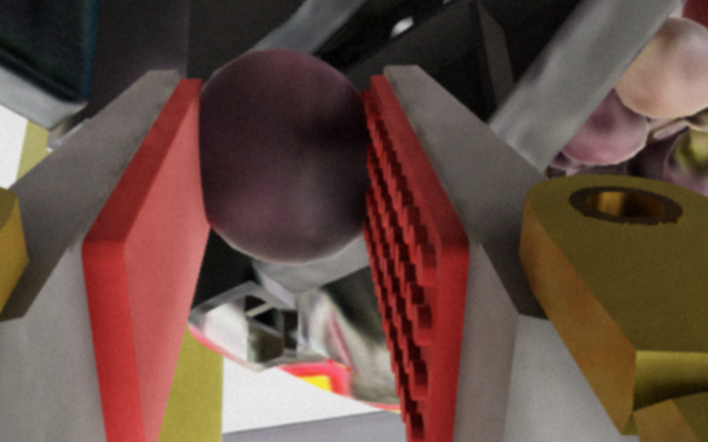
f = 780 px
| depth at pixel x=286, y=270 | 17.4 cm |
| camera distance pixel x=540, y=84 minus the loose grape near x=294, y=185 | 4.9 cm |
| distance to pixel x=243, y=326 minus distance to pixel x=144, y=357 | 14.4 cm |
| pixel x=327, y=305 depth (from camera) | 21.6 cm |
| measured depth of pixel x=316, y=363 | 20.8 cm |
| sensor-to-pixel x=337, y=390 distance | 22.4 cm |
